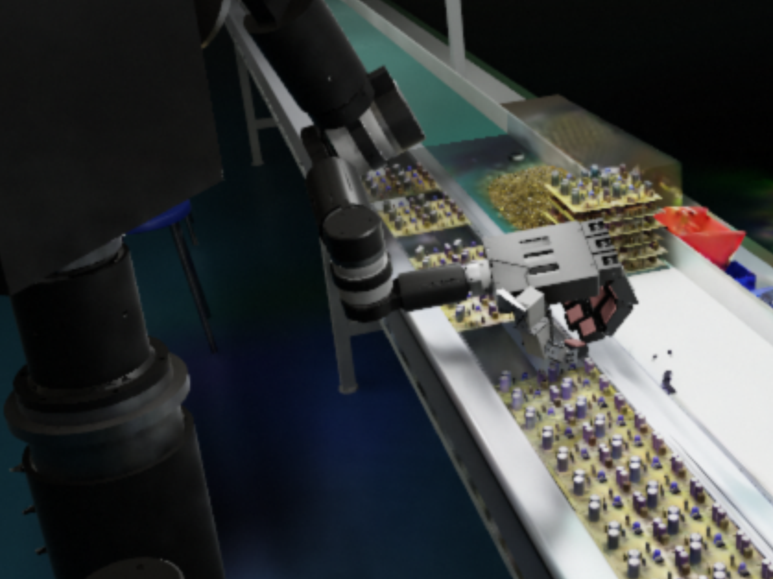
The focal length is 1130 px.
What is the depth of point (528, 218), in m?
2.00
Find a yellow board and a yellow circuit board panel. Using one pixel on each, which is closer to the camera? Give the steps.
Yellow board: pixel (432, 214), depth ~ 205.0 cm
Yellow circuit board panel: pixel (558, 406), depth ~ 141.6 cm
Compare the depths: 141.6 < 205.0
Answer: yellow circuit board panel
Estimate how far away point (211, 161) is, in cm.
112.0
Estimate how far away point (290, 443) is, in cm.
298.3
